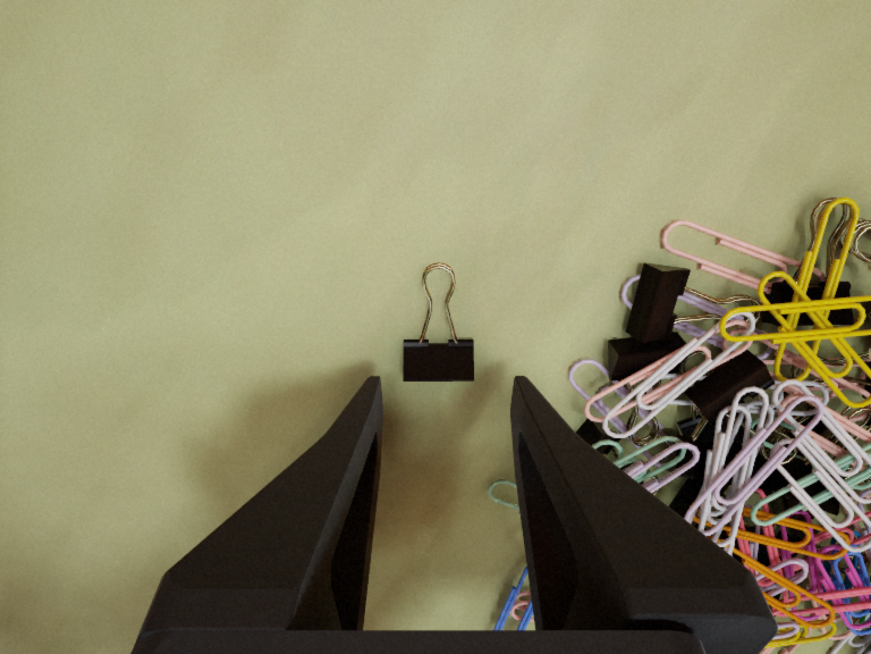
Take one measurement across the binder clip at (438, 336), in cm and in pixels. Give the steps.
Physical size ≈ 3.3 cm
Opposite edges: (438, 262), (438, 381)
Size in the image = 381 - 262 = 119 px
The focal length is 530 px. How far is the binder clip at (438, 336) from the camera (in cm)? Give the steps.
Distance from the camera = focal length · physical size / size in the image = 530 · 3.3 / 119 = 14.7 cm
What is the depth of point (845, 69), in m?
0.127
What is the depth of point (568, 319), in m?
0.151
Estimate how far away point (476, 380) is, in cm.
15.9
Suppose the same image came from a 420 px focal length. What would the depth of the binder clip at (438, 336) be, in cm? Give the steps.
Distance from the camera = focal length · physical size / size in the image = 420 · 3.3 / 119 = 11.6 cm
